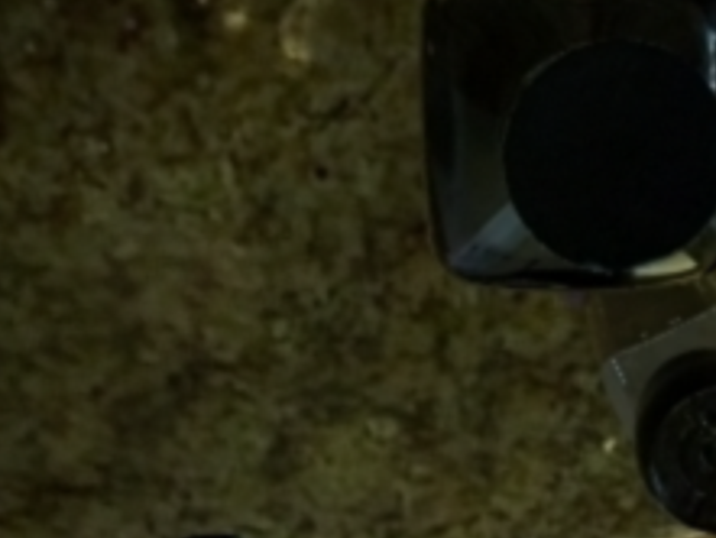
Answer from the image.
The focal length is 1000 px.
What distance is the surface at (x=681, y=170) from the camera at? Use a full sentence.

Seen from the camera, the surface at (x=681, y=170) lies at a depth of 13.7 centimeters.

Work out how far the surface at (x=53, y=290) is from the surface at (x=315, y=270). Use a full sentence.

A straight line from the surface at (x=53, y=290) to the surface at (x=315, y=270) would be 12.1 centimeters long.

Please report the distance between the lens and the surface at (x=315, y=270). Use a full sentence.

The range from the camera to the surface at (x=315, y=270) is 46.5 centimeters.

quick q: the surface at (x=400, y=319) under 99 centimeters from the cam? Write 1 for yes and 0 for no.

1

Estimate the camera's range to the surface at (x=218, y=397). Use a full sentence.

The surface at (x=218, y=397) is at a depth of 48.4 centimeters.

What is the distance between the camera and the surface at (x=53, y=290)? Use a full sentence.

From the viewpoint of this photo, the surface at (x=53, y=290) is 48.7 centimeters away.

